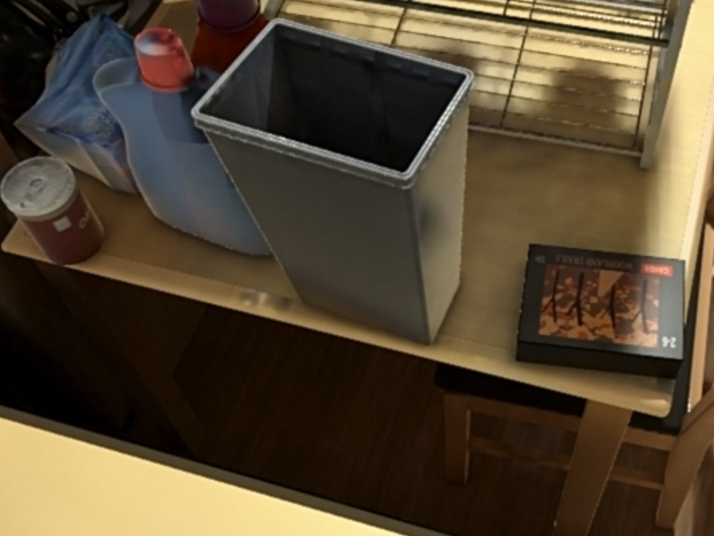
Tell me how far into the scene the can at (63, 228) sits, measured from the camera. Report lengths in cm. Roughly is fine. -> 117 cm
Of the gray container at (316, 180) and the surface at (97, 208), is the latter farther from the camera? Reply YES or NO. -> YES
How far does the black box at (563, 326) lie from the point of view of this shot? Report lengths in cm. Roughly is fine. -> 104 cm
